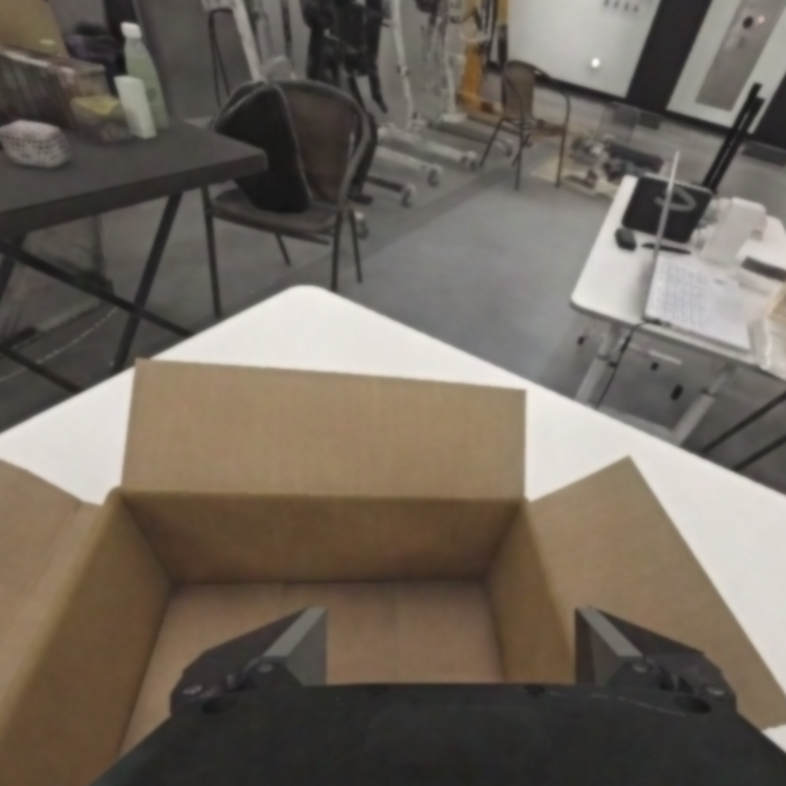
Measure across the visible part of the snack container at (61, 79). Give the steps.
Real span: about 14.2 cm
Opposite edges: (30, 118), (47, 51)
Span in pixels = sqrt((47 - 30)^2 + (118 - 51)^2) = 69 px
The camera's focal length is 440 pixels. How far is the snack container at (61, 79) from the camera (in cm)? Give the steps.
Depth = focal length * real span / span in pixels = 440 * 14.2 / 69 = 90.6 cm
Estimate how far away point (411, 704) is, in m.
0.064
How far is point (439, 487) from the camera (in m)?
0.254
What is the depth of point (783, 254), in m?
1.378
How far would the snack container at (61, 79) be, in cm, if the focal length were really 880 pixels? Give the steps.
Depth = focal length * real span / span in pixels = 880 * 14.2 / 69 = 181.1 cm
